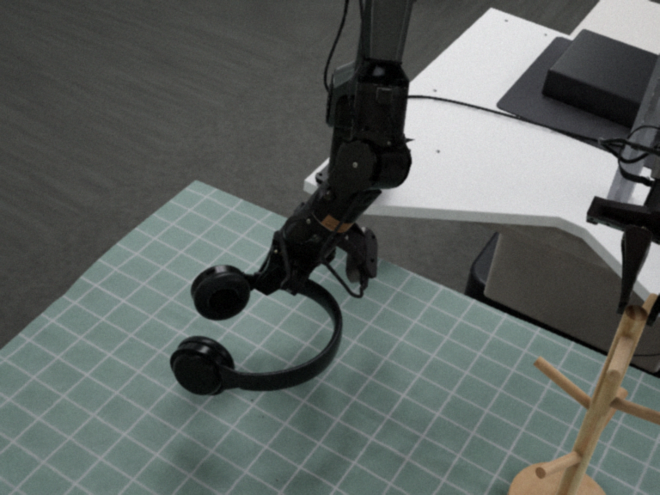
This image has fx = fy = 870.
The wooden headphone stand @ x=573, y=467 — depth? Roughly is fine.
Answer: 89 cm.
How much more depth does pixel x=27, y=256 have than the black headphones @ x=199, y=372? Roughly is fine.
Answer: 133 cm.
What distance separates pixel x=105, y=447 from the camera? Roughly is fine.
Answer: 99 cm.
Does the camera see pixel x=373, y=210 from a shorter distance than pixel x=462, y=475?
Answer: No.
